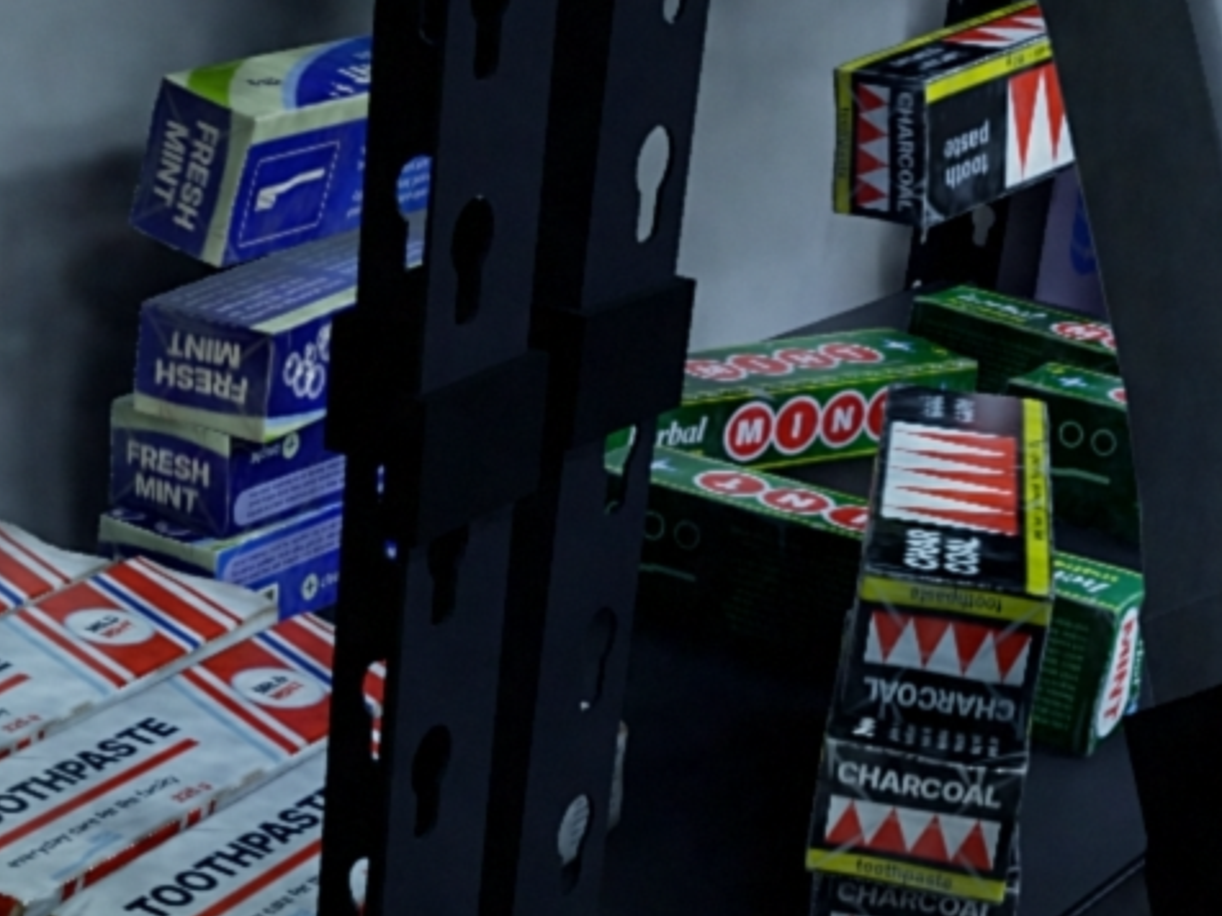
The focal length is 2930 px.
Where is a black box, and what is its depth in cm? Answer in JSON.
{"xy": [991, 459], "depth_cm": 78.8}
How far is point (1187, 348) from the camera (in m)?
0.55
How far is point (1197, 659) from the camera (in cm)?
54.1
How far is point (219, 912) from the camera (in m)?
0.68
